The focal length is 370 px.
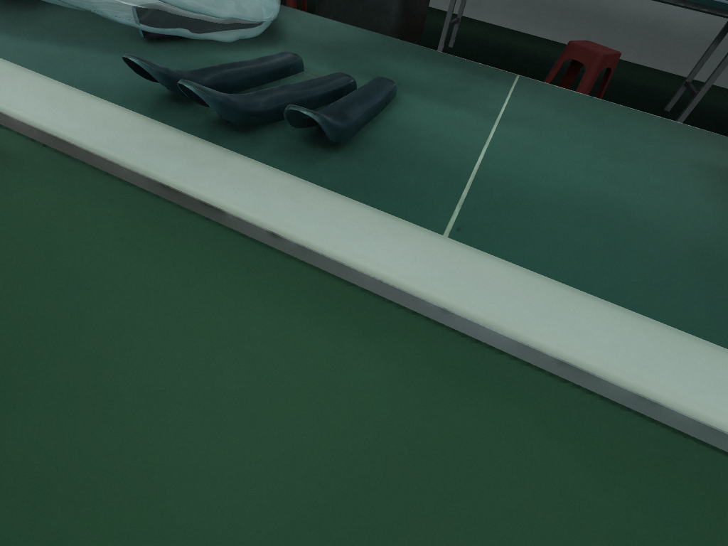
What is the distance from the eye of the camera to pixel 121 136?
0.586ft

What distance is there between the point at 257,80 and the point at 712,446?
0.290 metres

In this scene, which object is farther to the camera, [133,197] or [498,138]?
[498,138]

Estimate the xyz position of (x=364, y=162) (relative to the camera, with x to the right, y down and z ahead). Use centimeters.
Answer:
(0.0, -6.0, 19.8)

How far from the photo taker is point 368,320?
0.134 metres

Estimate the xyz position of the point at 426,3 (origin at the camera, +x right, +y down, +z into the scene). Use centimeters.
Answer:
(9.7, -42.1, 57.2)

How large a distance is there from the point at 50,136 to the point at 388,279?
0.568 ft

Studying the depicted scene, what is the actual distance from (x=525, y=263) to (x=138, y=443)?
152 mm

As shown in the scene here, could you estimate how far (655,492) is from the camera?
107 millimetres

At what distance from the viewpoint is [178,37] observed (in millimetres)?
290

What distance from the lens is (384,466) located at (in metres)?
0.100

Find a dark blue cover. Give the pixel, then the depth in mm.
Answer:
(272, 105), 208 mm

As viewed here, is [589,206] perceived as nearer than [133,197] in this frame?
No

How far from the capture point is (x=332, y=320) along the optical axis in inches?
5.19

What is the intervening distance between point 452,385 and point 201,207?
0.124m

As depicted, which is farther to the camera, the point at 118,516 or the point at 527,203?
the point at 527,203

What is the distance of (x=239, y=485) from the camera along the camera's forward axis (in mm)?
92

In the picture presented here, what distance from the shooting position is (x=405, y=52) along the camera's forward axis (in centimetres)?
36.2
